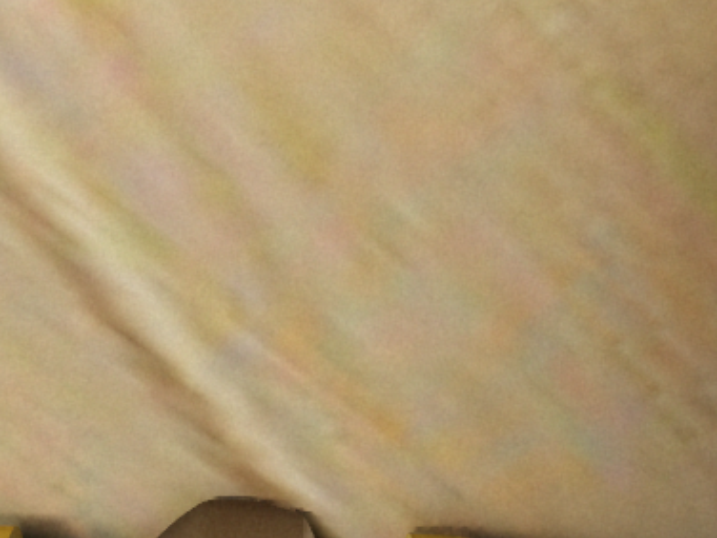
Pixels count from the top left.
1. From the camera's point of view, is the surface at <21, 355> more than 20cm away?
no
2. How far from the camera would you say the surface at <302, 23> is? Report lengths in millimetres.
71mm.
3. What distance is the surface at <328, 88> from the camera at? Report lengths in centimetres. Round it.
Approximately 7cm.
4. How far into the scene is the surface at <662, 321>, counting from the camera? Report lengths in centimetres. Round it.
Approximately 9cm.
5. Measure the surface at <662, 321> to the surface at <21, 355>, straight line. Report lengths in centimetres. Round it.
Roughly 5cm.
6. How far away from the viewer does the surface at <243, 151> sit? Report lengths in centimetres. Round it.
I'd say 8cm.
